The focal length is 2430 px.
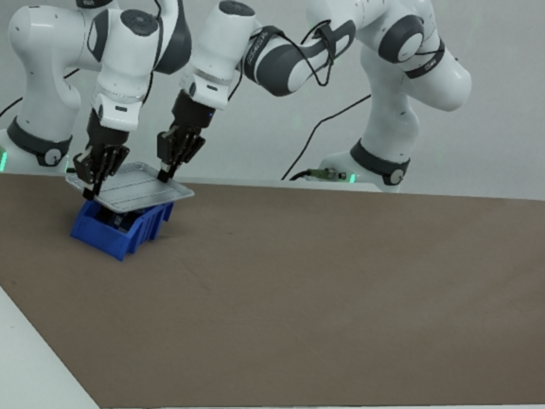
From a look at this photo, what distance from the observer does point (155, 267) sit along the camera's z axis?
4.405 meters

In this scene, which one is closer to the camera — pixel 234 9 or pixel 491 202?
pixel 234 9

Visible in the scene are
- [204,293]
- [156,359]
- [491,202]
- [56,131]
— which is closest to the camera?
[156,359]

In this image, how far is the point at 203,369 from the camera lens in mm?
4107

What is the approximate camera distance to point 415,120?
16.928 feet

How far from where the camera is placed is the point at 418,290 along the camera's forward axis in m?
4.693

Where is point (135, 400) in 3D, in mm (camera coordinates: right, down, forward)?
(-222, 318, 3932)

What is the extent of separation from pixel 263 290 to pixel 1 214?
50.0 centimetres

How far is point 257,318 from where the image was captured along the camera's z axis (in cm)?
435.2

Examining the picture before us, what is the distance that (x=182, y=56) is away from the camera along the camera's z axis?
429.2 cm

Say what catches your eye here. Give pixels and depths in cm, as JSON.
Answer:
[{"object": "blue plastic bin", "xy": [151, 227], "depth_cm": 448.8}, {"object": "silver metal tray", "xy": [132, 180], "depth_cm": 449.1}]

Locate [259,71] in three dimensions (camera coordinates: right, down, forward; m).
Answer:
(-0.023, -0.244, 4.460)

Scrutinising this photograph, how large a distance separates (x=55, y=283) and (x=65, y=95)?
539 mm

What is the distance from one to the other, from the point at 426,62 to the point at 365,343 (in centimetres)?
81.9

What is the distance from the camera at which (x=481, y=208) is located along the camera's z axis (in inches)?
204.04

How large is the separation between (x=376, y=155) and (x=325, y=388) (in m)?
1.060

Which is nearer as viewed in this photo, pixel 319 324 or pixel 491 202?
pixel 319 324

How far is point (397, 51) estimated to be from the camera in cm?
476.1
